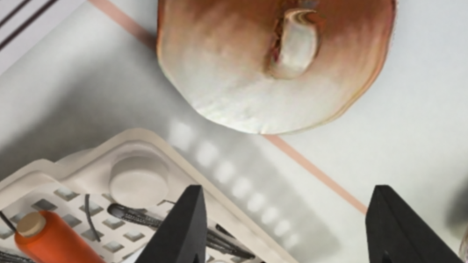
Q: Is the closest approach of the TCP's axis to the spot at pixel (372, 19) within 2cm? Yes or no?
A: No
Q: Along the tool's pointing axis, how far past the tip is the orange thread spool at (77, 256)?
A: Still 3.7cm.
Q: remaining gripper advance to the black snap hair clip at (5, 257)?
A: Roughly 4.3cm ahead of the tips.
